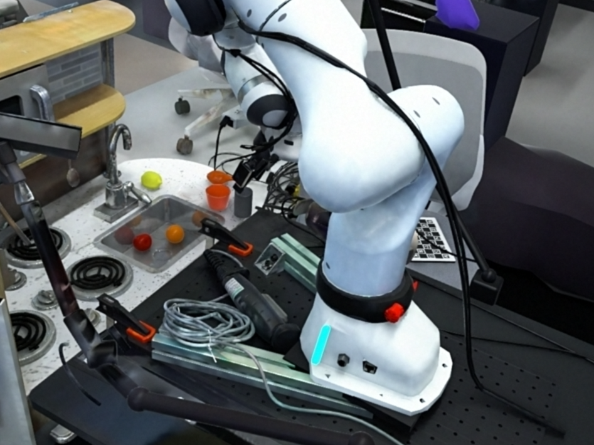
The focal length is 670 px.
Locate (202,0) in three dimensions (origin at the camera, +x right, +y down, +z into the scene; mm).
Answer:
(-118, -280, 854)

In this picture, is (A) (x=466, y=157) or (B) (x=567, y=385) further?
(A) (x=466, y=157)

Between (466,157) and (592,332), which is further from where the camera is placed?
(592,332)

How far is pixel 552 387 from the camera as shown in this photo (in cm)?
101.7

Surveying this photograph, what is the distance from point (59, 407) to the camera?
0.921 metres

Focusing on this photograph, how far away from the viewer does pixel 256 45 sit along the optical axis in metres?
1.287

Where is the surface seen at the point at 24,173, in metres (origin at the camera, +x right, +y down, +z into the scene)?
(-0.579, -0.105, 1.455)

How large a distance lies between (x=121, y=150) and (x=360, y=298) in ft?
7.222

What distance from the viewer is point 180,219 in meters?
1.619

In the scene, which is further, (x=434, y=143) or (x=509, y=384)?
(x=509, y=384)

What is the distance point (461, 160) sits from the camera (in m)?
1.746

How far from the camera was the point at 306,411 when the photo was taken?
0.925 meters

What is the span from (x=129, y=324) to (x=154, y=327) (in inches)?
1.51

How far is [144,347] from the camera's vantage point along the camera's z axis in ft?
3.312

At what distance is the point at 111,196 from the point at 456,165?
0.873 m

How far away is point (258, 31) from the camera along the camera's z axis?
0.799 metres

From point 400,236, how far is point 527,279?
5.630ft
